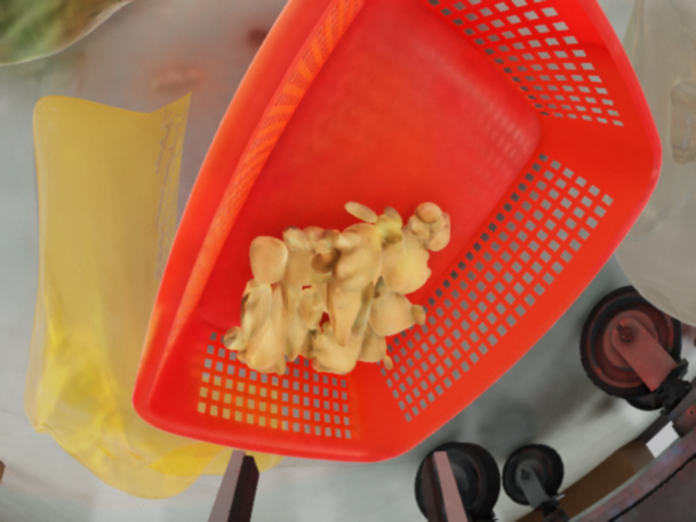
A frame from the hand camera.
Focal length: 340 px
**From where this photo was taken, how far away is the red plastic basket at [356, 126]?
(a) 7.9 inches
(b) 14.6 inches**
(a) 7.9 inches

**What is the distance between the camera and the tan branched ginger at [350, 246]?
(a) 17.1 inches
(b) 8.0 inches
(c) 3.7 inches**
(b) 8.0 inches

**Report the point-to-point distance between the tan branched ginger at [350, 246] and the red plastic basket at [356, 126].
(a) 3.0 inches
(b) 5.5 inches
(c) 1.6 inches
(d) 10.2 inches**
(a) 3.0 inches

